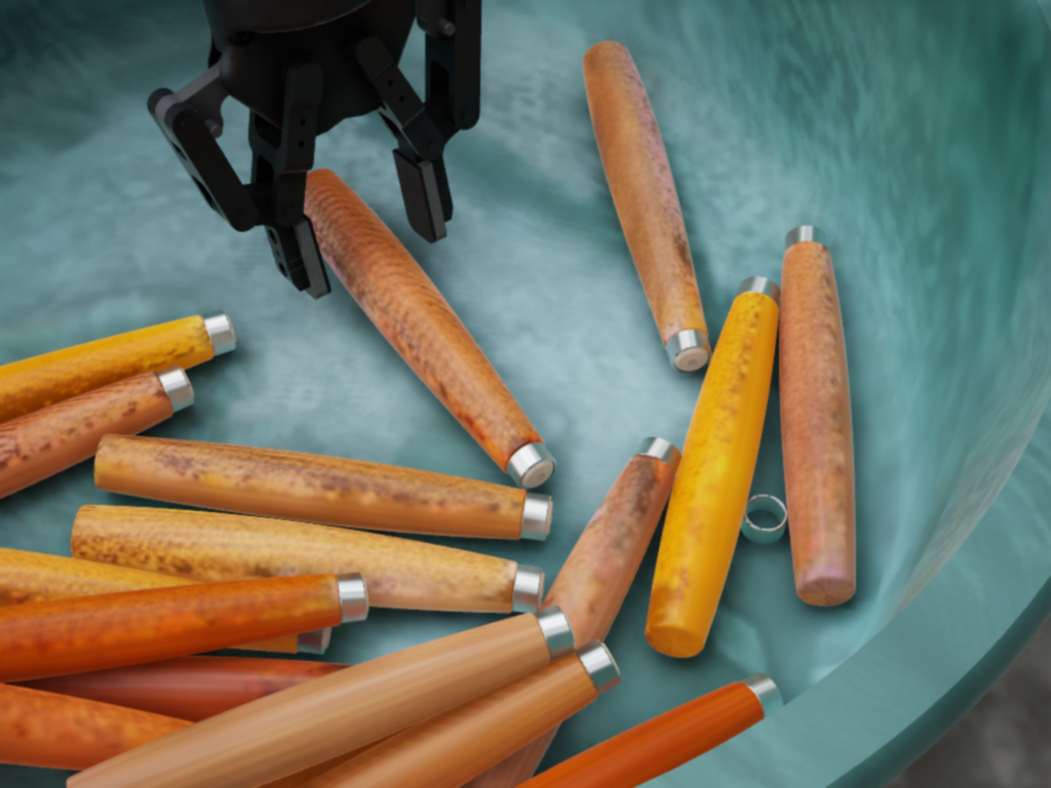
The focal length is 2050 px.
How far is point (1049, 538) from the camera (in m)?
0.600
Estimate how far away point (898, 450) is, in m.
0.814
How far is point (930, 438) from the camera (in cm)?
78.7
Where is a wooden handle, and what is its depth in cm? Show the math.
Position in the image: (367, 252)
Opposite edges: (396, 351), (451, 307)
Size in pixels = √((451 − 396)² + (351 − 307)²) = 70 px
True size ≈ 2.8 cm
Depth = focal length × true size / size in pixels = 2050 × 2.8 / 70 = 82.0 cm
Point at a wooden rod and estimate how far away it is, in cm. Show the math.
Position in the image: (236, 753)
Opposite edges: (309, 680), (337, 756)
Size in pixels = √((337 − 309)² + (756 − 680)²) = 81 px
True size ≈ 2.7 cm
Depth = focal length × true size / size in pixels = 2050 × 2.7 / 81 = 68.3 cm
